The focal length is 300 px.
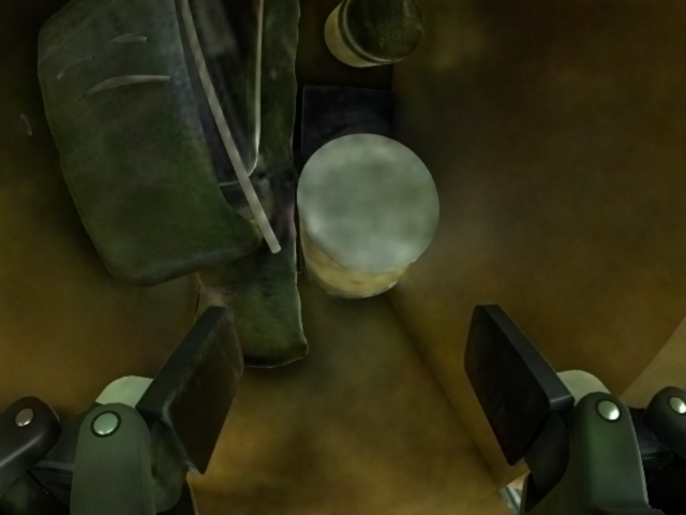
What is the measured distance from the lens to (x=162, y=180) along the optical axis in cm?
6.6

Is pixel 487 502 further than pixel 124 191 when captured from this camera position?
Yes

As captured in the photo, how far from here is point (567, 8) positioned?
0.054 metres

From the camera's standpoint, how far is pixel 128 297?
0.103m

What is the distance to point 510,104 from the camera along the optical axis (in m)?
0.097

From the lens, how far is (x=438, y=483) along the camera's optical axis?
0.123 meters

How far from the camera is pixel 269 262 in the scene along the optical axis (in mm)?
217

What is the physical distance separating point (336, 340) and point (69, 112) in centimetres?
20.0

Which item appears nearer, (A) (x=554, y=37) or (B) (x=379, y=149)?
(A) (x=554, y=37)

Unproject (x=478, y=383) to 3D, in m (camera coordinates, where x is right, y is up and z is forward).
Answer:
(0.035, -0.032, 0.067)

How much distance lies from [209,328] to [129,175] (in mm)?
45

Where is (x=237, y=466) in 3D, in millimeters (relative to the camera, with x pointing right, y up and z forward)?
(-53, -105, 119)

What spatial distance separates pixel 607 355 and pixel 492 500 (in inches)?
4.33

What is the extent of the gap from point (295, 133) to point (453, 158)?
12.0cm

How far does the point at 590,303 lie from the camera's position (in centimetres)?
7.5

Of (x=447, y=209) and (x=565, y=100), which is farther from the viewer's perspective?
(x=447, y=209)

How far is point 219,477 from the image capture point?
0.111 meters
